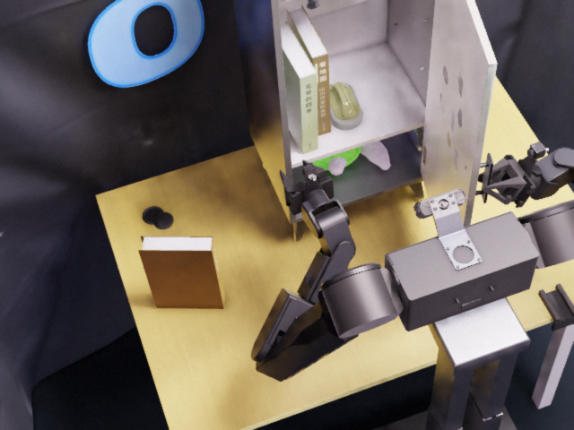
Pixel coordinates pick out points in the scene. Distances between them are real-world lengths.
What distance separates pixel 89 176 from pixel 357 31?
829 millimetres

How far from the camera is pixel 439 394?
212.2cm

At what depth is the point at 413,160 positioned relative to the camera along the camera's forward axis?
2.678 metres

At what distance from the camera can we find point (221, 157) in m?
2.893

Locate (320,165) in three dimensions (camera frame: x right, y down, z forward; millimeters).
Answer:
(85, -126, 2619)

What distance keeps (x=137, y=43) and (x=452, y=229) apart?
1.026 m

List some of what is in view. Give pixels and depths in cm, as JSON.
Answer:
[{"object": "brown book", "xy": [192, 267], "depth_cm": 245.2}]

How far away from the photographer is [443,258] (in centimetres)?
189.9

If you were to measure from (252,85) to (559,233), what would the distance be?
0.890 m

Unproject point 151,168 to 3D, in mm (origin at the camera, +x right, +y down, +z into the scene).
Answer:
(-380, -129, 2894)

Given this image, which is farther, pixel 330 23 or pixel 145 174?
pixel 145 174

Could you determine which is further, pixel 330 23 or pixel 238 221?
pixel 238 221

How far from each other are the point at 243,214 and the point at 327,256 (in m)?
0.588

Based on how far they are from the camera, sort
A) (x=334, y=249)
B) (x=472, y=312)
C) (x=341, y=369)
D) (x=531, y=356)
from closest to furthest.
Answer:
(x=472, y=312), (x=334, y=249), (x=341, y=369), (x=531, y=356)

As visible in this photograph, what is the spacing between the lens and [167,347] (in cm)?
255.5

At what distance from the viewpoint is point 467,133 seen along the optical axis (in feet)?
6.732

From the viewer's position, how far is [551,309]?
253.7cm

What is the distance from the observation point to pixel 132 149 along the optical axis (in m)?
2.811
